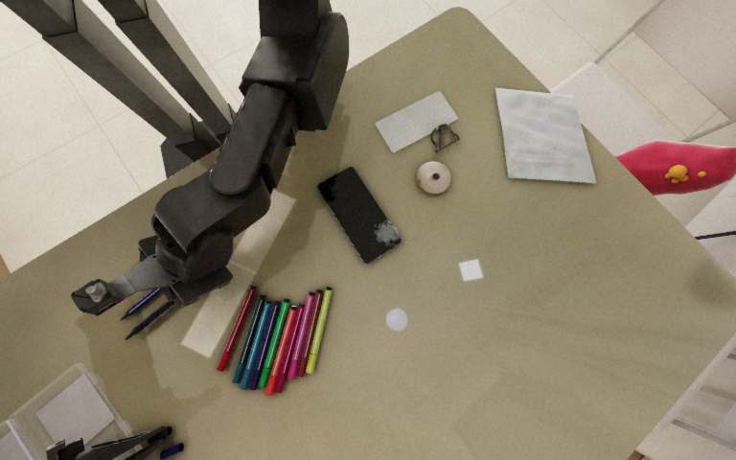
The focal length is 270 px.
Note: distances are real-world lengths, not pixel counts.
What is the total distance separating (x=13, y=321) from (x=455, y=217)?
2.334ft

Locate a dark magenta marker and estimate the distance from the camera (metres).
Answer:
(292, 341), 0.405 metres

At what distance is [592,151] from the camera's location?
1.685 feet

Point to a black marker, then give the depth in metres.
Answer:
(168, 304), 0.397 metres

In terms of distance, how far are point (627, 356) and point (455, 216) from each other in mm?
356

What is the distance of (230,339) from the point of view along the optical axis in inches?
15.79

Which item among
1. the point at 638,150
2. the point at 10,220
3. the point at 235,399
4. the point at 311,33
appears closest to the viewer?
the point at 311,33

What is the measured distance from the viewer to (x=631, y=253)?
18.64 inches

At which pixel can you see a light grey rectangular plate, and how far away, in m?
(408,125), 0.503 m

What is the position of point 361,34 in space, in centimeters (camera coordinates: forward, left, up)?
(145.8, 3.4, 106.8)

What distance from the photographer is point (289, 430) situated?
0.389 m

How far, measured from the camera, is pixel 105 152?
1243mm

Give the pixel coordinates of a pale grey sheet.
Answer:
[538,126]

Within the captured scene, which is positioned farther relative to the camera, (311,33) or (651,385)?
(651,385)

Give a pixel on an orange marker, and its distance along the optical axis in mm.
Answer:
[289, 317], 412 mm

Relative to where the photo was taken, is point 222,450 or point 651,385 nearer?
point 222,450

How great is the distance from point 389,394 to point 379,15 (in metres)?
1.812

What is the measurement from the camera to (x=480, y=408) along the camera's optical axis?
40.8cm

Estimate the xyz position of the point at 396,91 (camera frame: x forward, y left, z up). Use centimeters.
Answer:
(52.0, -5.5, 27.1)

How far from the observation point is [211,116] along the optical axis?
22.91 inches

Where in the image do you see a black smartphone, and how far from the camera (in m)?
(339, 193), 0.461 m

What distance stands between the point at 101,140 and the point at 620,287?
76.49 inches

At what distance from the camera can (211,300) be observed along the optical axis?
422mm
